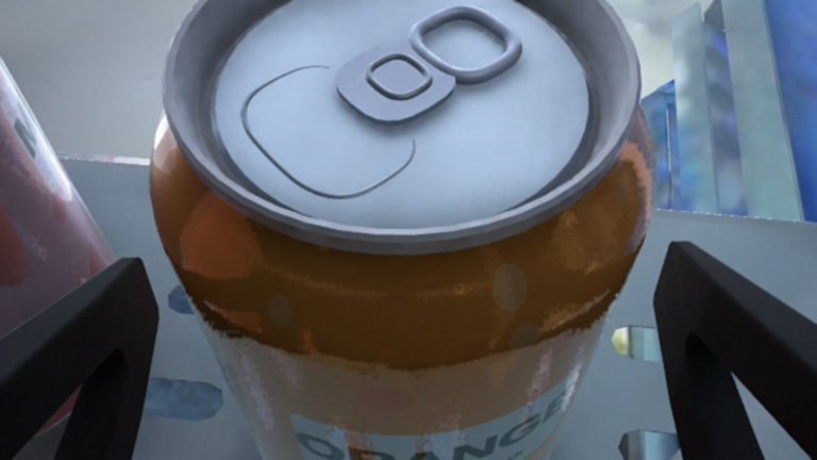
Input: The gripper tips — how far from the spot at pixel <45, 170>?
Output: 75 millimetres
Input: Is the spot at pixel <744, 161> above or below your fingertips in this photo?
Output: above
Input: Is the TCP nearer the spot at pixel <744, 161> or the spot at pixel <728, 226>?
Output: the spot at pixel <728, 226>
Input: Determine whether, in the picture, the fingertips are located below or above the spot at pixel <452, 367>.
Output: above
